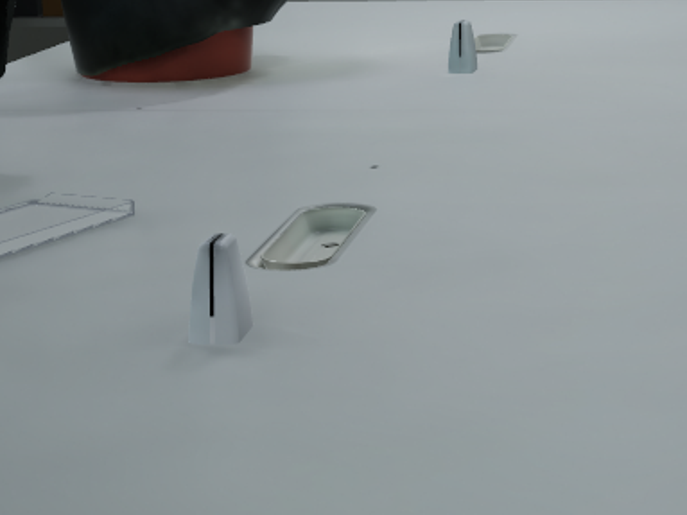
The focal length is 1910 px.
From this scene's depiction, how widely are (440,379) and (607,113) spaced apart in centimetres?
95.9

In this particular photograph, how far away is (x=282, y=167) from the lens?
170.2 cm

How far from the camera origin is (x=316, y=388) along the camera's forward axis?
103.9 centimetres

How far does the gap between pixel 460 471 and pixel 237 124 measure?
109.0cm

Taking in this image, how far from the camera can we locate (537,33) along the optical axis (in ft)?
8.859

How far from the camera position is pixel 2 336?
1.165m

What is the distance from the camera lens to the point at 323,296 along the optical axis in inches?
48.70

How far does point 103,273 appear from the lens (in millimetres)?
1320

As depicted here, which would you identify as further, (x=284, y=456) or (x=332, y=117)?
(x=332, y=117)

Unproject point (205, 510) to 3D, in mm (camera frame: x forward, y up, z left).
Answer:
(860, -114, 62)

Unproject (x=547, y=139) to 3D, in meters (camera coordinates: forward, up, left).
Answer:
(1.814, 0.113, -0.195)

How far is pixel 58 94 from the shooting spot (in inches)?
86.96

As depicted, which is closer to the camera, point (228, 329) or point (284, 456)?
point (284, 456)

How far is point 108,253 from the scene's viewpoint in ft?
4.528

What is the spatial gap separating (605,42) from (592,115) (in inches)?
25.62

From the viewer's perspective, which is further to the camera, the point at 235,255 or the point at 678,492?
the point at 235,255

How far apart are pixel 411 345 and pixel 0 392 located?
0.238m

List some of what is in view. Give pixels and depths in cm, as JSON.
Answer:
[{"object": "small tapered block", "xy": [226, 313], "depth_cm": 113.1}]
